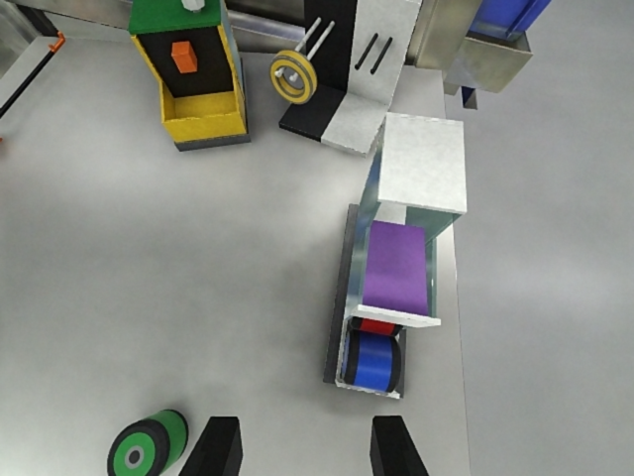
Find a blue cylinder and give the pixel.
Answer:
[372, 352]

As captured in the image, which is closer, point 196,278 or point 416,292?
point 416,292

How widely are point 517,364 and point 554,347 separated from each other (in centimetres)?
16.4

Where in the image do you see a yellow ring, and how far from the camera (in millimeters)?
(290, 60), 222 millimeters

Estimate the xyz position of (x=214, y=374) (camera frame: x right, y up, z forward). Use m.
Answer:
(-0.086, -0.115, 0.214)

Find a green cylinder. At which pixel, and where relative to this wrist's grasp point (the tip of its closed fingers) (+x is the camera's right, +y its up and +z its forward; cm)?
(168, 431), offset (-9.8, -5.4, 7.1)

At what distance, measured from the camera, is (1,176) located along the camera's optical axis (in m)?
0.289

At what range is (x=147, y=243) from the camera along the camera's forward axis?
0.846 ft

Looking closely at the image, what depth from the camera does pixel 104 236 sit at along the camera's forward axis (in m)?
0.261

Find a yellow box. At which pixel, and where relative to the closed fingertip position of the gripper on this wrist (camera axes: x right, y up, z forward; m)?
(191, 111), offset (-0.140, 0.226, 0.188)

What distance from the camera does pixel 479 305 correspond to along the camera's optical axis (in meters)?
1.010

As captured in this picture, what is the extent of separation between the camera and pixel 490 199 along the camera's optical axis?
1188 millimetres

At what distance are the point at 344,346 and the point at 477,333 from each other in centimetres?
100.9

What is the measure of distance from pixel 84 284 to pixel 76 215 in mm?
80

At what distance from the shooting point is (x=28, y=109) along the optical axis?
1.072 ft

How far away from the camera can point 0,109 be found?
0.306m

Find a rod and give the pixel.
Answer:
[24,86]

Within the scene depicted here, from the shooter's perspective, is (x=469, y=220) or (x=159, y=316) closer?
(x=159, y=316)

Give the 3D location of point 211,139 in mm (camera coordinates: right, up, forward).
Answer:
(-120, 112, 289)

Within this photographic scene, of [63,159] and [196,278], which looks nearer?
[196,278]

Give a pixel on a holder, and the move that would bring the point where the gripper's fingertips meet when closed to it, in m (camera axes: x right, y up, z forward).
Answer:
[433, 164], offset (0.068, 0.120, 0.034)

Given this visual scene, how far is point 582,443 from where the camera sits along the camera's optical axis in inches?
33.22

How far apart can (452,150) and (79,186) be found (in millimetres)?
368
